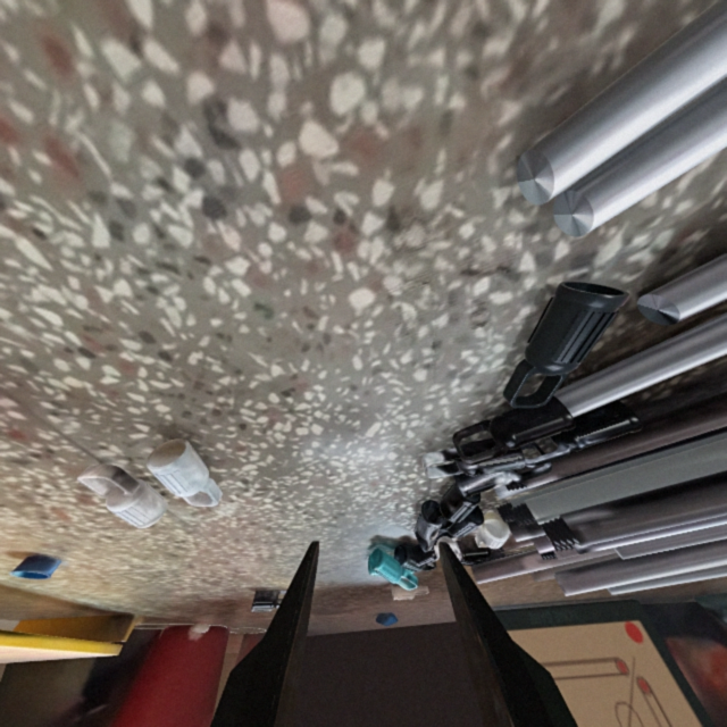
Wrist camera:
[INFO] remaining end effector advance to the black end cap @ (565, 334) (meters): 0.05
[INFO] claw alignment to the black end cap @ (565, 334) (meters; use signs: + is right and up): [0.10, 0.08]
[INFO] TCP line-up move for the uncapped gray pole @ (579, 142) (meters; positive means right and up): [0.07, 0.14]
[INFO] gap fingertips the loose dark hanger @ (429, 528) (meters): 0.22
[INFO] pixel (565, 459) horizontal side vs hand: right
